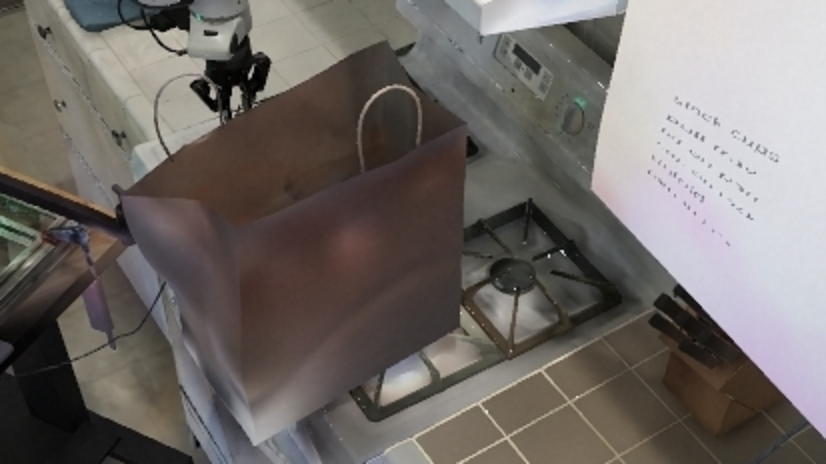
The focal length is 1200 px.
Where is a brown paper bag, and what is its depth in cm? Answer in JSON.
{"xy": [311, 285], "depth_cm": 148.5}
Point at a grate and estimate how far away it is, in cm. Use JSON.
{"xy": [561, 329], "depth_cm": 181.1}
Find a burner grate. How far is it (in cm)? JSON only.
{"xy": [409, 401], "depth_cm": 170.0}
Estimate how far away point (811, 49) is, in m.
1.065
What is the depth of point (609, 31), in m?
1.893
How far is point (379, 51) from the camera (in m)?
1.564
